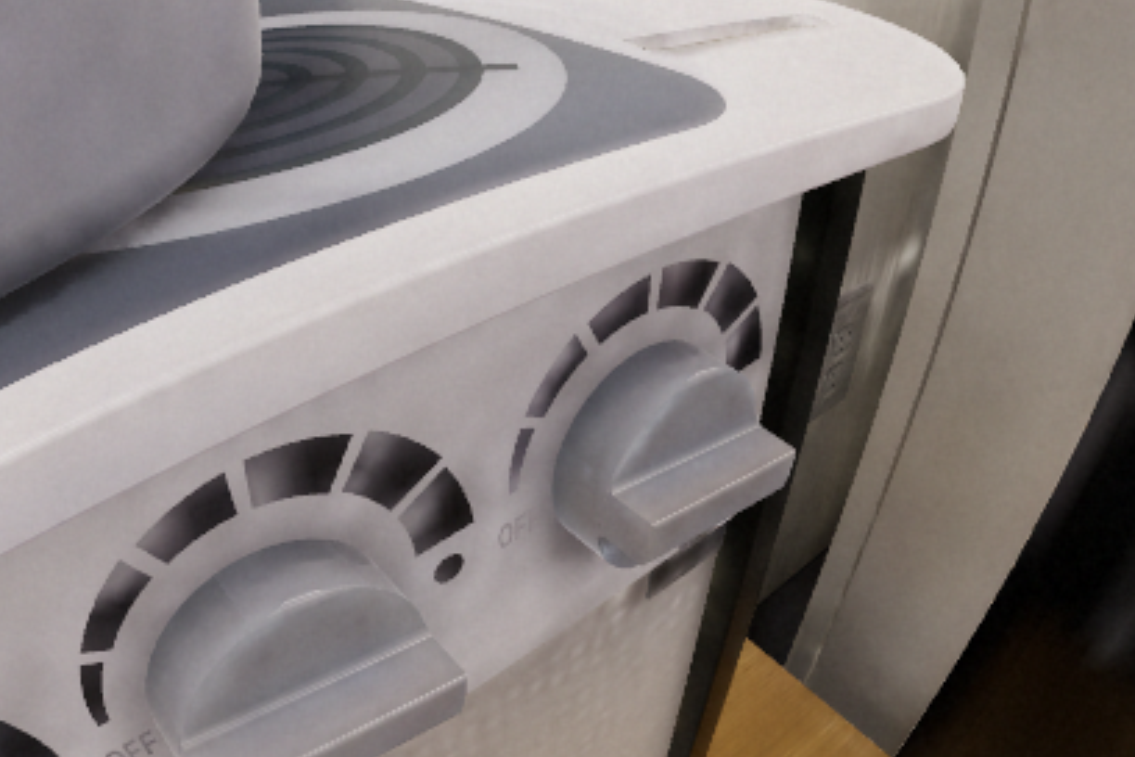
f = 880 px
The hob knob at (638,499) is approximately 0.04m in width.
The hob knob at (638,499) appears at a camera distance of 0.13m.
